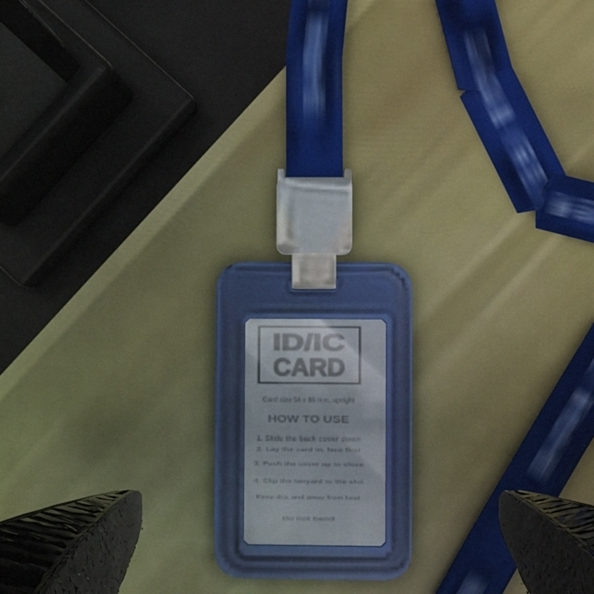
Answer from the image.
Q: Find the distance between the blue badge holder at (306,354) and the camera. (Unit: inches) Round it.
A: 10
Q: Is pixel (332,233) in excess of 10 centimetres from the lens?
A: yes
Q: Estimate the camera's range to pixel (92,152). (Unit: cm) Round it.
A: 67
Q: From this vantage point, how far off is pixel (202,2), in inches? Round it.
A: 28
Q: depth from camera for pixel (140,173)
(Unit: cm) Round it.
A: 70
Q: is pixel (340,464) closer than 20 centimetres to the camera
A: no
